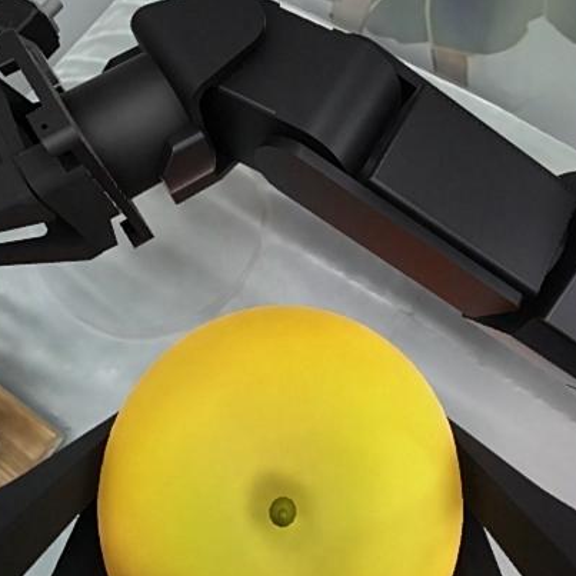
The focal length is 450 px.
### nearer the camera? pixel (39, 513) or pixel (402, 257)
Pixel (39, 513).

### For this image, determine the depth of pixel (3, 70). [inches] Roughly is fine.
7 inches.

### Which lies at the greater depth: pixel (283, 496) or pixel (362, 156)?
Pixel (362, 156).

### What depth would a depth sensor at the camera report for pixel (53, 535), in inches? Roughly is fine.
3 inches.

### Pixel (76, 535): less than 5 inches from camera?
Yep.

### Length of the straight line joining pixel (76, 535) and pixel (362, 156), in inches? Roughly is fine.
7 inches.

